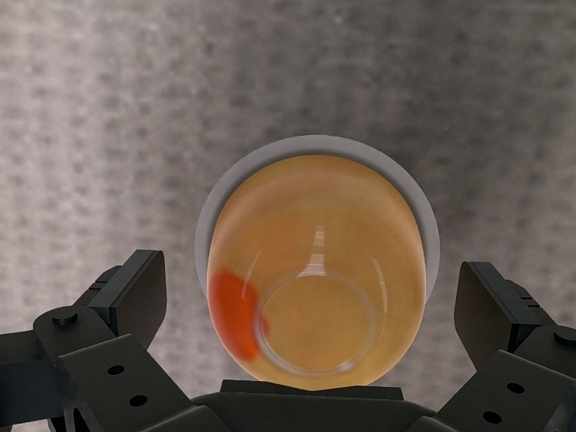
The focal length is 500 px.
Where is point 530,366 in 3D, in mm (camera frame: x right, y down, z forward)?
(40, 25, 82)

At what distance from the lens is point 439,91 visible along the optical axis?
163 mm

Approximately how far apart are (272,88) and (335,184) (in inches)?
1.69

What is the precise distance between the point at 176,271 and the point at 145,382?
0.374ft

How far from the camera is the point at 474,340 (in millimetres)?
130

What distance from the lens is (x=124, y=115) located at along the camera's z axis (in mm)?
171

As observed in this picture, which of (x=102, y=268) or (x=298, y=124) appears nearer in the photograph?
(x=298, y=124)

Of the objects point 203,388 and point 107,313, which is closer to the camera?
point 107,313

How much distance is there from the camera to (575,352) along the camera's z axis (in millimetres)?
95

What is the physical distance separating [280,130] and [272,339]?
71mm

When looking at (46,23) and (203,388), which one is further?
(203,388)

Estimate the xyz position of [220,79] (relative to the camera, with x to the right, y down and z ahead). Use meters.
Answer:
(-0.022, -0.045, 0.166)

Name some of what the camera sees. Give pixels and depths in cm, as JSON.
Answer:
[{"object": "jelly cup", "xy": [357, 224], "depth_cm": 13.5}]

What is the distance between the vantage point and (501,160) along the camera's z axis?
16.9 cm

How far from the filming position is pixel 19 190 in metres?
0.182

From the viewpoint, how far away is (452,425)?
68 mm

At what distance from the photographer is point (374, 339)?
0.448 feet

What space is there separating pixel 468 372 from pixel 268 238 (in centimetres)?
11.0
